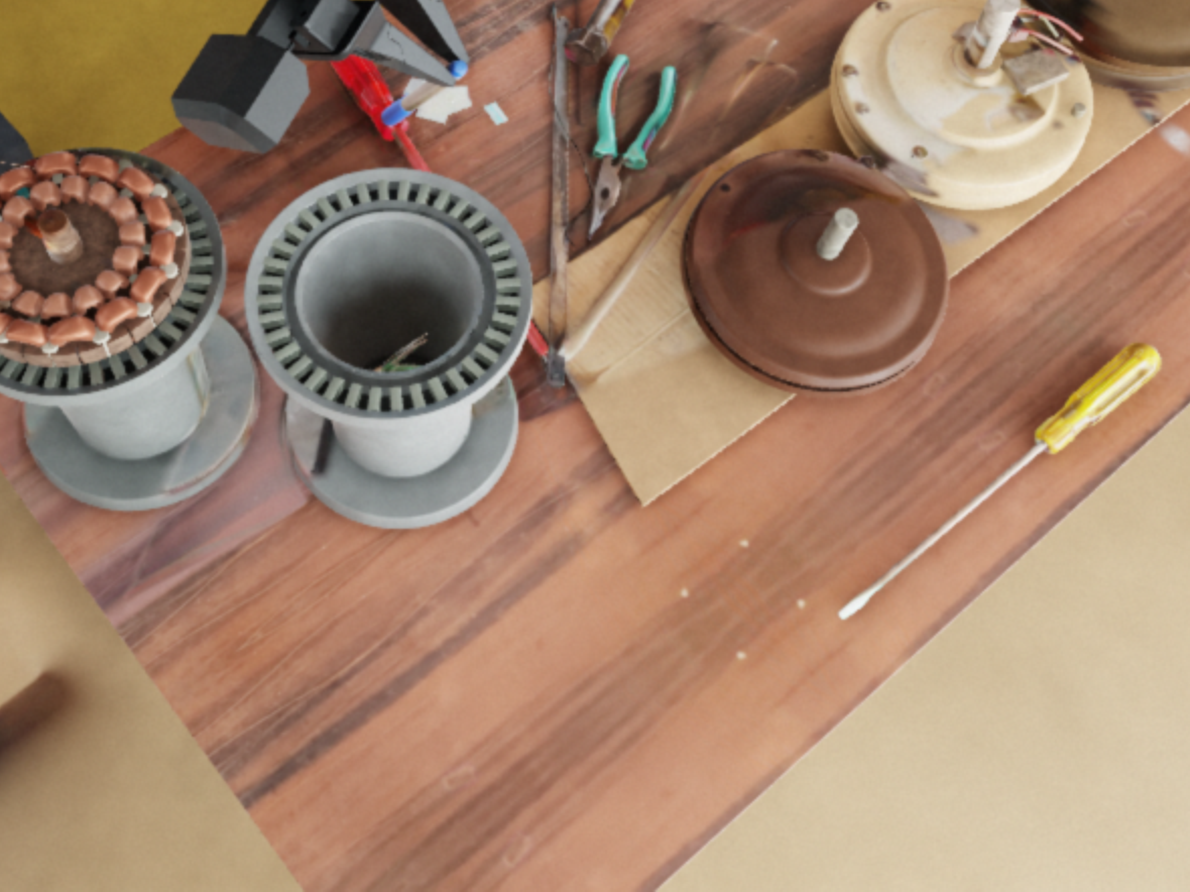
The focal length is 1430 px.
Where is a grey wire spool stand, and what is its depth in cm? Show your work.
Pixel: (353, 269)
Opposite edges: (254, 348), (522, 348)
Size in pixels = 522 - 254 = 268 px
Actual size: about 14.3 cm
Distance = focal length * actual size / size in pixels = 1430 * 14.3 / 268 = 76.3 cm
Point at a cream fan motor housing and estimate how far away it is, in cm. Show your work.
Pixel: (959, 109)
Opposite edges: (830, 96), (1092, 96)
Size in pixels = 1092 - 830 = 262 px
Actual size: about 18.5 cm
Distance = focal length * actual size / size in pixels = 1430 * 18.5 / 262 = 101.0 cm
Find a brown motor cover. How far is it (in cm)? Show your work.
Pixel: (854, 279)
Opposite edges: (719, 177), (910, 368)
Size in pixels = sqrt((910 - 719)^2 + (368 - 177)^2) = 270 px
Actual size: about 18.0 cm
Distance = focal length * actual size / size in pixels = 1430 * 18.0 / 270 = 95.3 cm
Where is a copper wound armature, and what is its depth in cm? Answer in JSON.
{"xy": [97, 243], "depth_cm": 76.1}
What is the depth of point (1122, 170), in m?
1.048
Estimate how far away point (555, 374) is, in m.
0.944
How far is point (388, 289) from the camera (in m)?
0.865
